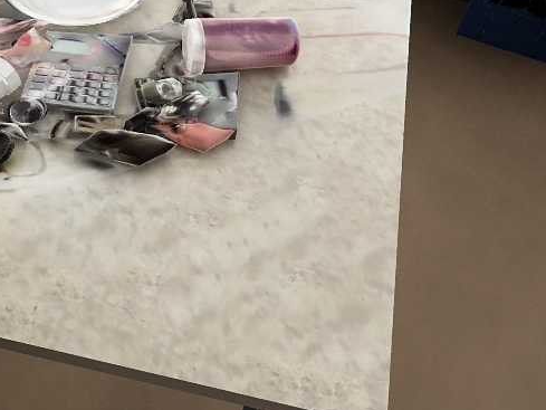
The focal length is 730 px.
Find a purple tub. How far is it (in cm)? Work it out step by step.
Position in the image: (220, 34)
Edges: (182, 46), (300, 44)
Size in the image = √((300 − 182)² + (46 − 44)²) = 118 px
True size ≈ 17.5 cm
Depth = focal length × true size / size in the image = 730 × 17.5 / 118 = 108.3 cm
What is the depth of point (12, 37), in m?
1.091
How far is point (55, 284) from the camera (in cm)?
84.5
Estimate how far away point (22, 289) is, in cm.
83.7
